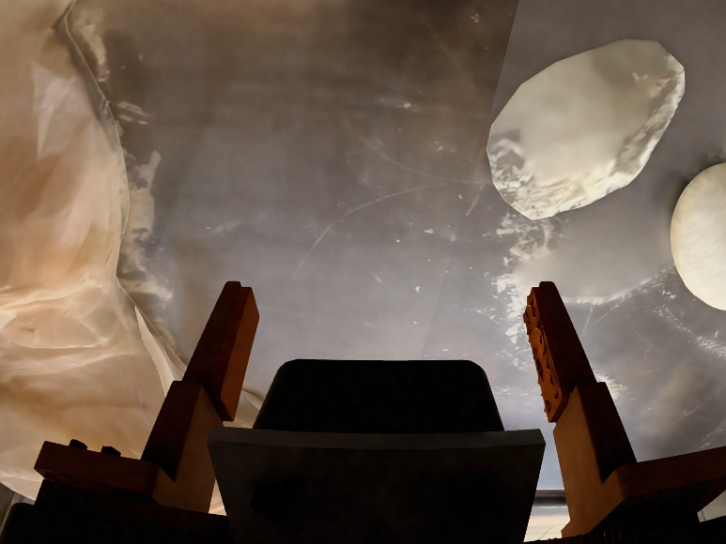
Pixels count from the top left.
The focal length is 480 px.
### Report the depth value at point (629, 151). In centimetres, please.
The z-distance from the camera to point (629, 151) is 26.3 cm.

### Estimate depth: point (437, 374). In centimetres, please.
Point (437, 374) appears at a camera distance of 4.9 cm.

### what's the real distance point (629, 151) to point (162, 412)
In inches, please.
Between point (629, 151) and point (162, 412), the distance is 11.4 in.

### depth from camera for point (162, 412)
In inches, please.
In camera coordinates, point (162, 412) has a depth of 3.6 in.

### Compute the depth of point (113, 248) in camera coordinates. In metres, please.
The distance between the lens and point (113, 248) is 0.323 m.

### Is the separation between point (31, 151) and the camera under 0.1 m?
No

